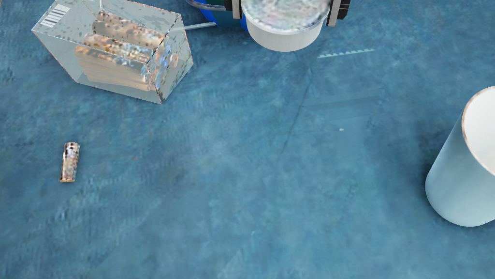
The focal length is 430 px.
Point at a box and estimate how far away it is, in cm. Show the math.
Location: (146, 47)
Endpoints: (35, 24), (192, 64)
Span in the image = √((192 − 35)² + (64 − 24)²) = 162 px
Real span ≈ 14.7 cm
Distance = focal length × real span ÷ span in the image = 430 × 14.7 ÷ 162 = 39.0 cm
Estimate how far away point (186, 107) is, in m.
0.433
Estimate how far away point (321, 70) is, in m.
0.451
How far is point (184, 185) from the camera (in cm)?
39.2
